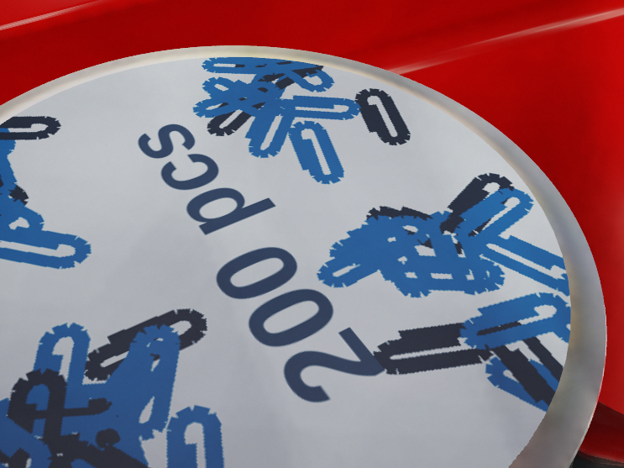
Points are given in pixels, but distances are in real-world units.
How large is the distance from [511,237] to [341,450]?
0.03 metres

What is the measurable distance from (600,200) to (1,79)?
0.17 metres

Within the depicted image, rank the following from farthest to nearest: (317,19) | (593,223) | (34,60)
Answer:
(593,223) > (317,19) > (34,60)

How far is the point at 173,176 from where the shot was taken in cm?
7.0

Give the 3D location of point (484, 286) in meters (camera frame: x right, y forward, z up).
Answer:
(0.015, 0.063, -0.004)

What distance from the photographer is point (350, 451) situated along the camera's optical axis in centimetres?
5.2

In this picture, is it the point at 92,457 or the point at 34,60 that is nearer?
the point at 92,457

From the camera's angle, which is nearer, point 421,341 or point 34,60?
point 421,341

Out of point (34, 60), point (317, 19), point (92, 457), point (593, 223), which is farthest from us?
point (593, 223)

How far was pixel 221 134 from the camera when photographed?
0.246 ft

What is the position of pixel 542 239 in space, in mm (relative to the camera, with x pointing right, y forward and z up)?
(21, 67, 0)

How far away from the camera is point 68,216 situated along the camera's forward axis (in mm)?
66

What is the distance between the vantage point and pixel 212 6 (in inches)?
5.99

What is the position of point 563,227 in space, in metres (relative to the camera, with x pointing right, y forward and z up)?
(0.023, 0.068, 0.001)

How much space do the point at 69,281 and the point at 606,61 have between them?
0.20 metres

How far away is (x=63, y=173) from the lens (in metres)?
0.07

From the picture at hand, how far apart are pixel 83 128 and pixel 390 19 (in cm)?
13.3

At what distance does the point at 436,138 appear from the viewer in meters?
0.08

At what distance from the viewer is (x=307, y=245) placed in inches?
2.55

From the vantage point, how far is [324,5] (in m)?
0.17

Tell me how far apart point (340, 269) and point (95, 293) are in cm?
2.1

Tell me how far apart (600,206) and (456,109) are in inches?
6.08

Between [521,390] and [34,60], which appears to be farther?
[34,60]
